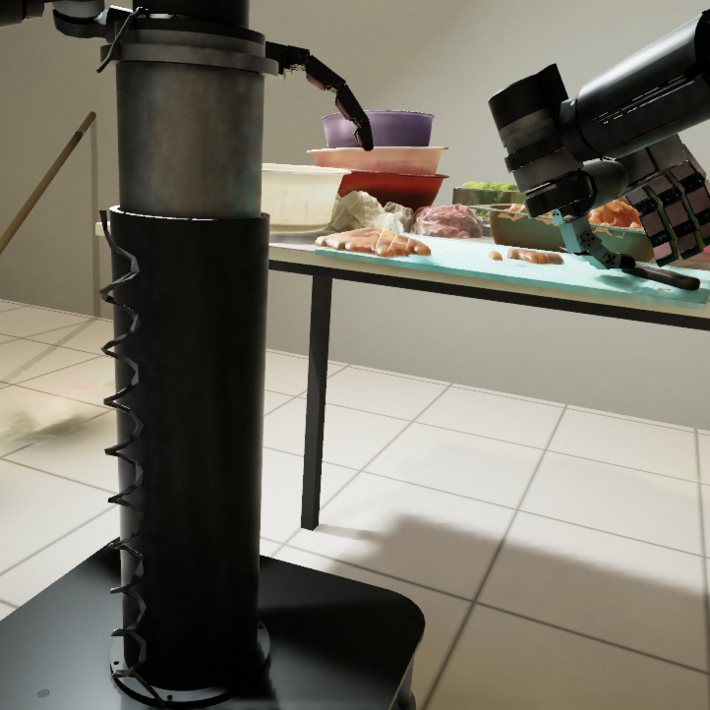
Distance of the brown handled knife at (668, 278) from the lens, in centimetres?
Roughly 93.3 centimetres
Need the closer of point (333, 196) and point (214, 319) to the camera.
Point (214, 319)
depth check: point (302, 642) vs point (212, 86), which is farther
Point (302, 642)
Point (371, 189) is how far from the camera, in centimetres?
Roughly 147.4 centimetres
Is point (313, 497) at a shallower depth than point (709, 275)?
No
